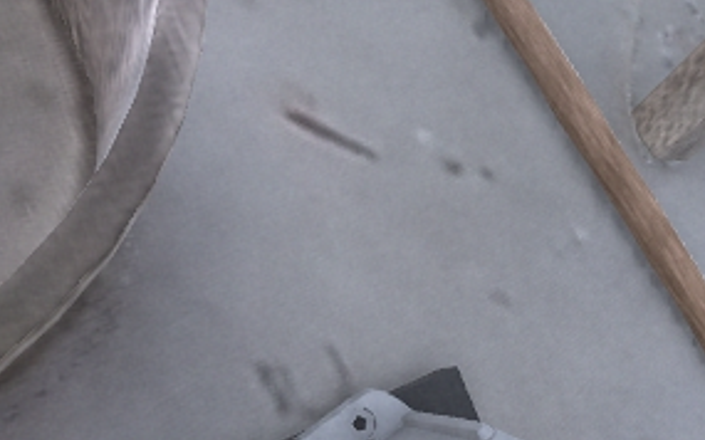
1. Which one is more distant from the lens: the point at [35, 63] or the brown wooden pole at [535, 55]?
The brown wooden pole at [535, 55]
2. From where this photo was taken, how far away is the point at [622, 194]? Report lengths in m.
0.390 m
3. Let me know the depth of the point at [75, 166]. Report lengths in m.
0.182 m
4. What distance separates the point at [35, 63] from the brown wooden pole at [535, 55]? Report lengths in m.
0.331 m
